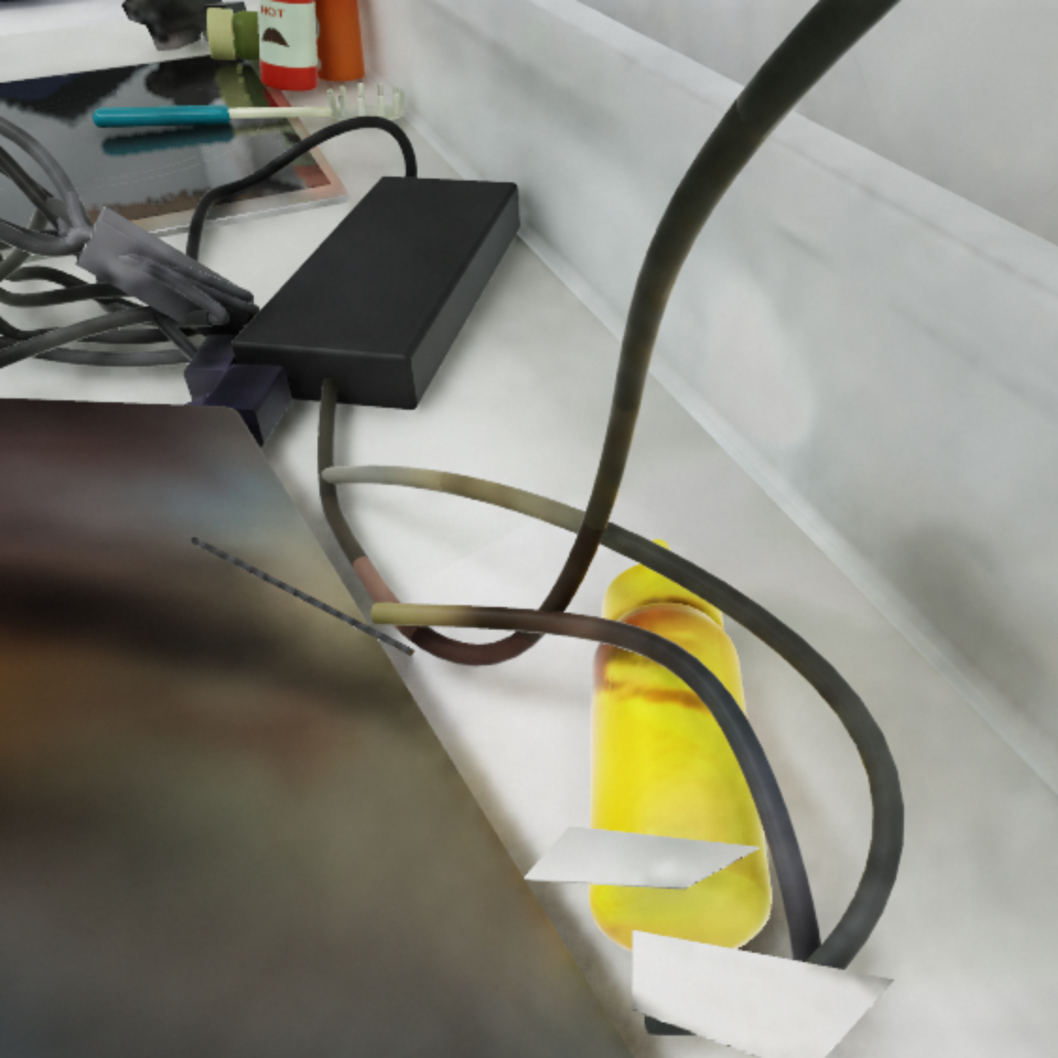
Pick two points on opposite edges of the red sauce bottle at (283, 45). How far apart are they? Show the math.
Real span: about 3.5 cm
Edges: (259, 46), (315, 44)
Apparent span = sqrt((315 - 259)^2 + (46 - 44)^2) = 56 px
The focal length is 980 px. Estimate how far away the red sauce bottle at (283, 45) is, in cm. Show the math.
Depth = focal length * real span / apparent span = 980 * 3.5 / 56 = 61.2 cm
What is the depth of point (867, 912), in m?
0.17
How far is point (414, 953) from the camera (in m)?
0.17
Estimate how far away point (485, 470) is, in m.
0.33
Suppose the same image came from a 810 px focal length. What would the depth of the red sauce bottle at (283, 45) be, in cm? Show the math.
Depth = focal length * real span / apparent span = 810 * 3.5 / 56 = 50.6 cm
